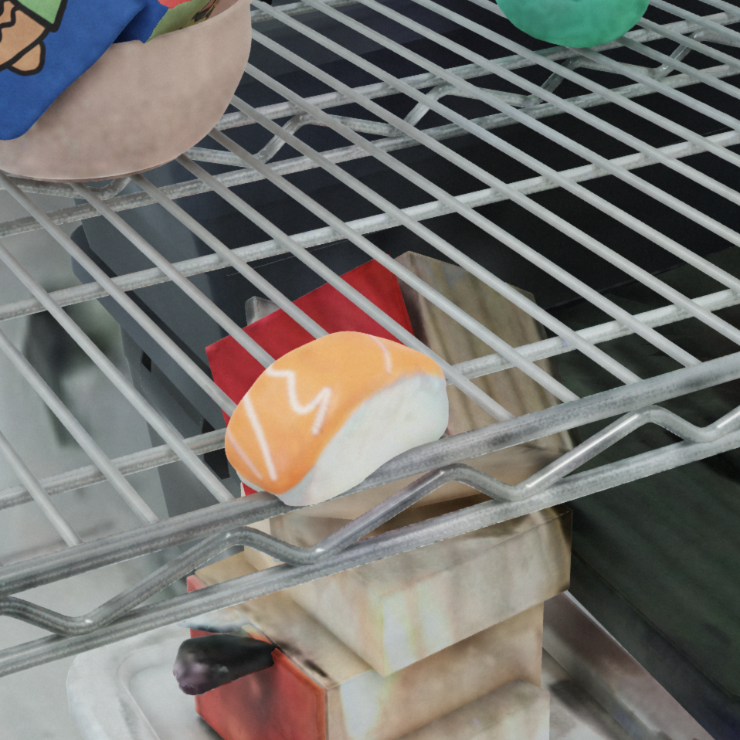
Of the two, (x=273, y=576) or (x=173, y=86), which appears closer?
(x=273, y=576)

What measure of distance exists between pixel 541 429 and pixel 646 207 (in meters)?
0.95

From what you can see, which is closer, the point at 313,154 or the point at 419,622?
the point at 313,154

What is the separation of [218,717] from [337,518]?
0.498 feet

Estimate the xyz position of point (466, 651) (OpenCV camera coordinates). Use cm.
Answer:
(4.9, 14.3, 102.9)

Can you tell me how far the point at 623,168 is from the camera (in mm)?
696

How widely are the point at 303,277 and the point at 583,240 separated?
2.336 feet

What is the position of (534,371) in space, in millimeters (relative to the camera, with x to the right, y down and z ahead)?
(45, 1, 554)

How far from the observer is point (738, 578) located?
1.06 meters

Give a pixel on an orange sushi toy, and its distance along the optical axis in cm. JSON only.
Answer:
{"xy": [329, 446], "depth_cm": 48.8}

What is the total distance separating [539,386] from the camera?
1.00 meters

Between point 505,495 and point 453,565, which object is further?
point 453,565

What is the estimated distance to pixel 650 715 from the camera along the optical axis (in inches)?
42.85

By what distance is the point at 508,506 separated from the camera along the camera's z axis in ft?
1.74

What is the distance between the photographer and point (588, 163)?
4.586 feet

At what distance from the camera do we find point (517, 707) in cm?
105.3

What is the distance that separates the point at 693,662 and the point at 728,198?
39.9 centimetres

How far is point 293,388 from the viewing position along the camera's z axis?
1.617 ft
